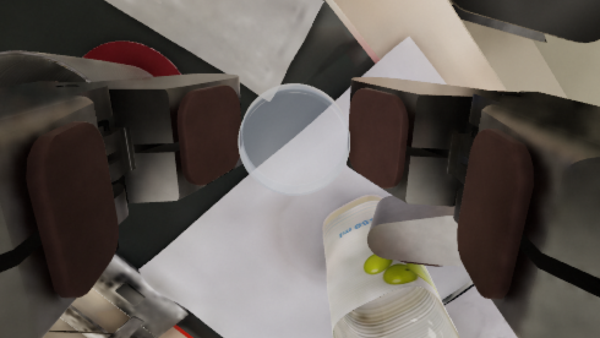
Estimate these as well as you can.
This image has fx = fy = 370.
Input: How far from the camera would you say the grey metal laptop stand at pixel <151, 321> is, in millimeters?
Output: 346
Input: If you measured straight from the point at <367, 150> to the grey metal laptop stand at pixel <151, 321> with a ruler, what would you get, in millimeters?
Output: 309
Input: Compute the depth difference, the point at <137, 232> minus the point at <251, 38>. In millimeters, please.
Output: 55
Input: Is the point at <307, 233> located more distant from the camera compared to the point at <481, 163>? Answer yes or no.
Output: yes
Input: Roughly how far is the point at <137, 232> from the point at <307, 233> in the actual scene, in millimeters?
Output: 144
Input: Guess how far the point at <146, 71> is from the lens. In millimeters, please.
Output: 267
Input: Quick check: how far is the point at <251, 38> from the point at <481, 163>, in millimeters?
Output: 225
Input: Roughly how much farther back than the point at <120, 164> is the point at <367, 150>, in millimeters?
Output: 21
